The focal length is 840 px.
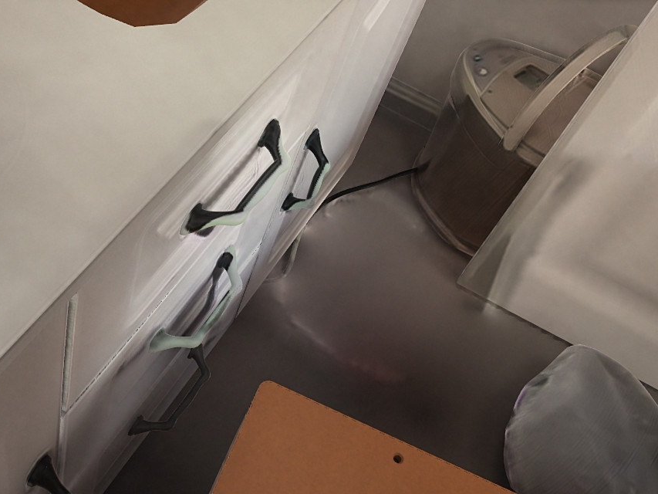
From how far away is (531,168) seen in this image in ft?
4.187

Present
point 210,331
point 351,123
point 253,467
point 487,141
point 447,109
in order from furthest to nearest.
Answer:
point 447,109, point 487,141, point 351,123, point 210,331, point 253,467

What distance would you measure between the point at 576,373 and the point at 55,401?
33.15 inches

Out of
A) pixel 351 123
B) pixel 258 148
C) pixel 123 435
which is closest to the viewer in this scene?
pixel 258 148

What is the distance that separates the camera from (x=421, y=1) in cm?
114.7

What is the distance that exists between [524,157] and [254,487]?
0.689m

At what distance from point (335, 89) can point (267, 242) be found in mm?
240

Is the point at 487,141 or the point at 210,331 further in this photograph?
the point at 487,141

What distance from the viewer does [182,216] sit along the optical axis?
61.9 centimetres

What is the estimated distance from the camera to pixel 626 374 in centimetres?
125.3

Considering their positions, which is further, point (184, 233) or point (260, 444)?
point (260, 444)

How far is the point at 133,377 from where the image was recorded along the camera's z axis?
79.6 centimetres

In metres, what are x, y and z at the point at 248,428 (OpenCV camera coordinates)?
(-0.082, 0.186, 0.856)

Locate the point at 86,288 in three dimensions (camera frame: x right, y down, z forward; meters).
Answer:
(-0.150, 0.025, 0.514)

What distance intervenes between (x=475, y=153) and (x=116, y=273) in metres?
0.882

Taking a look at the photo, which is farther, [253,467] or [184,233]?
[253,467]

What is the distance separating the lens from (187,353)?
1011 mm

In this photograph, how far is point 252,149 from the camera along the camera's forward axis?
0.704m

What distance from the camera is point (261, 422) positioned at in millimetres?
864

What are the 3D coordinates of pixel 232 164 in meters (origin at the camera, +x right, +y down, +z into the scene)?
(-0.077, -0.066, 0.669)

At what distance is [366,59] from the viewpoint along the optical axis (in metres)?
0.996

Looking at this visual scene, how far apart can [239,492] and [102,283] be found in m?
0.357

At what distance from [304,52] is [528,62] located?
31.36 inches
